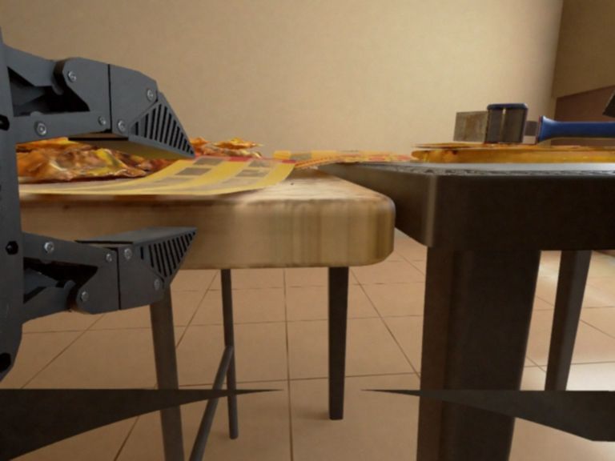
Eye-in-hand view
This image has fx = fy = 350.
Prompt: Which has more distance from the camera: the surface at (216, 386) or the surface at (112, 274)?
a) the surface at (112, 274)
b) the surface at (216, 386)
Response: b)

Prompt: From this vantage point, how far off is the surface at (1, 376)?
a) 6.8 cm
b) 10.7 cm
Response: a)

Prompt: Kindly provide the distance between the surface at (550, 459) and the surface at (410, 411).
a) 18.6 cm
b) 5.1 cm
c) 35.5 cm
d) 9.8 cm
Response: c)

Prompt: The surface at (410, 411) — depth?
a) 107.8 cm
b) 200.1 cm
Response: a)

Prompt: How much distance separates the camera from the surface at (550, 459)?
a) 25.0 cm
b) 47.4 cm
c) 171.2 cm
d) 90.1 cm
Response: d)

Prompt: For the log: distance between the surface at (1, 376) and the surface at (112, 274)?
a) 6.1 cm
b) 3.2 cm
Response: a)

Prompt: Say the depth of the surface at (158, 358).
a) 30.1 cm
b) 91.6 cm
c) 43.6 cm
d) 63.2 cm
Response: c)

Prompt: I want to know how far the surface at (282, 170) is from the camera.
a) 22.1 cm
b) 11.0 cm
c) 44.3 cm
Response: c)

